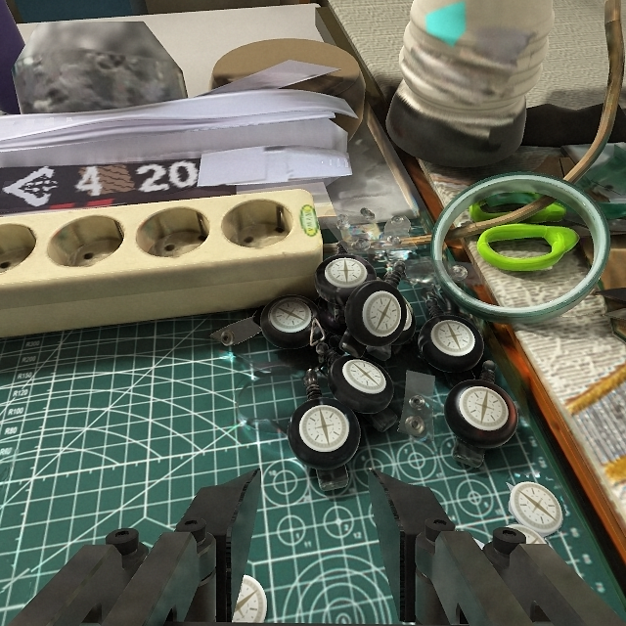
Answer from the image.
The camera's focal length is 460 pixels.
In the gripper's frame, the transparent snap straps at 362,242 sits relative to its pointing line, up or down, at 9.2 cm up.
Looking through the wrist camera, the vertical separation between the gripper's forward line and the round black keychain at 318,421 is 0.9 cm up.
The gripper's remaining advance to be level with the surface at 174,355 is 8.5 cm.
Distance from the claw tips to the pale green ring at 504,313 is estimated at 13.0 cm.
Right now, the surface at 318,124 is 24.9 cm from the gripper tips.
The planar move that aligns the end effector with the surface at 174,355 is 7.4 cm left and 3.3 cm up.
